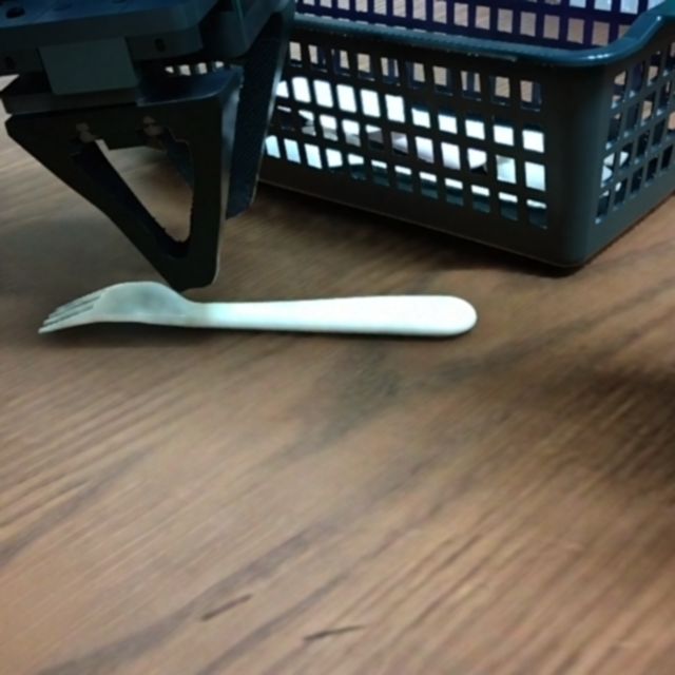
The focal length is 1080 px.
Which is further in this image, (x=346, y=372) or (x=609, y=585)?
(x=346, y=372)

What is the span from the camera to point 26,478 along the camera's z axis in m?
0.328

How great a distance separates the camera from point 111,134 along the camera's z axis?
0.313m

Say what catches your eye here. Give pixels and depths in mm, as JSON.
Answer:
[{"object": "white fork", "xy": [421, 316], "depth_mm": 369}, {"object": "dark basket", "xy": [583, 100], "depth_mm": 350}]

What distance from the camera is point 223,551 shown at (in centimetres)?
29.2

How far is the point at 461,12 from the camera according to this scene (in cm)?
70.0

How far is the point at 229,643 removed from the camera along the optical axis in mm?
264

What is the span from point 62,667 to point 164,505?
6.0cm

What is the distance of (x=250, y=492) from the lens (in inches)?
12.28

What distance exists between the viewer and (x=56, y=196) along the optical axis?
511 millimetres

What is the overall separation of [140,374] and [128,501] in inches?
2.65

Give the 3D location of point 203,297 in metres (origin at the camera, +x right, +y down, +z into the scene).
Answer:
(-0.052, -0.015, 0.413)

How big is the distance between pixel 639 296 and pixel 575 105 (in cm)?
7.4

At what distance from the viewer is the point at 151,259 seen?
0.355 m

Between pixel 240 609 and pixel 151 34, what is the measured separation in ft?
0.500

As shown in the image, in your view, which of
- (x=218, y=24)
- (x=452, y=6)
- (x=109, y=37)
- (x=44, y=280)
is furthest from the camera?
(x=452, y=6)

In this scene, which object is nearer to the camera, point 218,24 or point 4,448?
point 218,24

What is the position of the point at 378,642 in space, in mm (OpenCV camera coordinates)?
(10, 74, 259)
